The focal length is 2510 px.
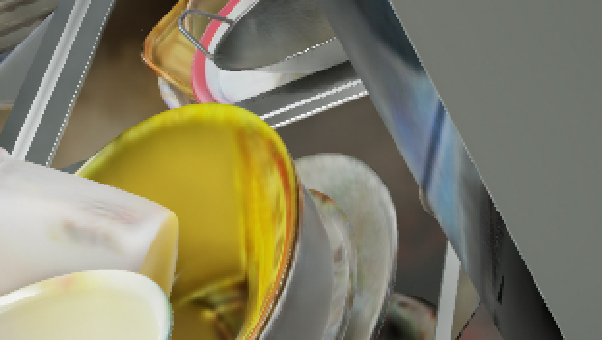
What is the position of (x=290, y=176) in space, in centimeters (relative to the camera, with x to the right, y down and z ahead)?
(-0.8, 0.5, 180.0)

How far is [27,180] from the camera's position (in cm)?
182.2

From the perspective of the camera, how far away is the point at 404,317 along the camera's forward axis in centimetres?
198.4

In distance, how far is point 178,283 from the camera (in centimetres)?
193.0

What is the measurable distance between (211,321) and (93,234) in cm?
14.0

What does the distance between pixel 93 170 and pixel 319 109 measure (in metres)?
0.193

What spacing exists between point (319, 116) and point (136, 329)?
1.197 ft

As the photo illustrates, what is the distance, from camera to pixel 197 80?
2.240m

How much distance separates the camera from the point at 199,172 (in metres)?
1.915

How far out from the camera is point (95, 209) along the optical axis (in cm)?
180.7

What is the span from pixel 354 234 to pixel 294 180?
8.6 centimetres

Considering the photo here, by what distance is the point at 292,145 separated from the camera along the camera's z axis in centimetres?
203.8

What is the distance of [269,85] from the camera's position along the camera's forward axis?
219.9cm

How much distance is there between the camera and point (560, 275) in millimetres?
1345

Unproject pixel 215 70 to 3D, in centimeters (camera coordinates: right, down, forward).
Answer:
(-7.7, -8.9, 224.2)

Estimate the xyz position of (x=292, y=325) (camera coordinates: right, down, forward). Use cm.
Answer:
(-0.6, 10.9, 176.4)
